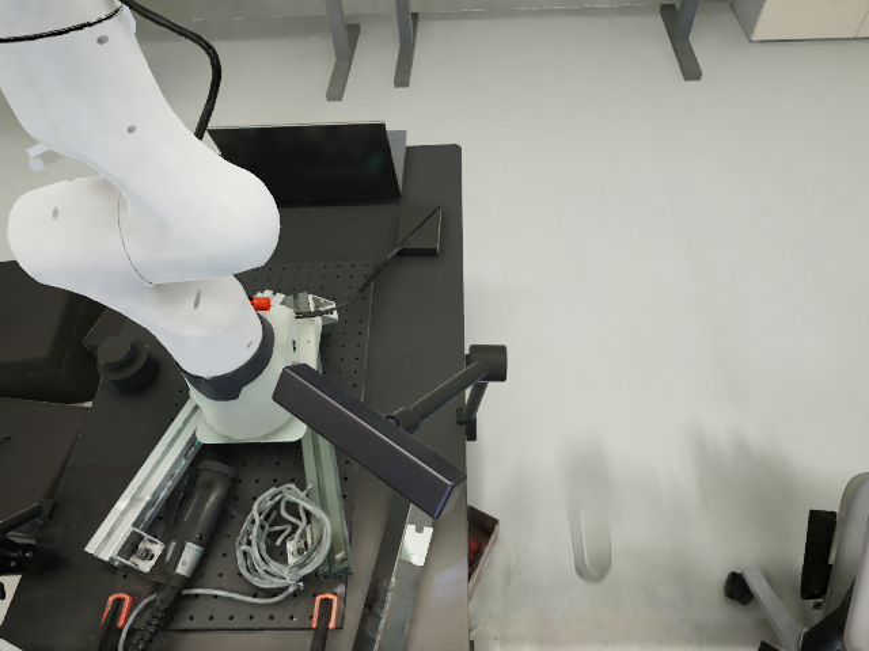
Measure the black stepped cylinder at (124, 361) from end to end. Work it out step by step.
Actual span: about 9.7 cm
Edges: (104, 341), (149, 386)
Span in the image = sqrt((149 - 104)^2 + (386 - 341)^2) = 64 px
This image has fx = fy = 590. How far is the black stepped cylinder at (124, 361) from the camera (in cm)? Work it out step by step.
Distance = focal length * actual span / span in the image = 590 * 9.7 / 64 = 89.4 cm
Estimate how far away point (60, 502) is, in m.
0.85
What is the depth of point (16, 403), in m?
1.59
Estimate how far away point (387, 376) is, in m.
0.94
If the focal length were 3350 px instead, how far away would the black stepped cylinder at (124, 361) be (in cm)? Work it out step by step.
Distance = focal length * actual span / span in the image = 3350 * 9.7 / 64 = 507.7 cm
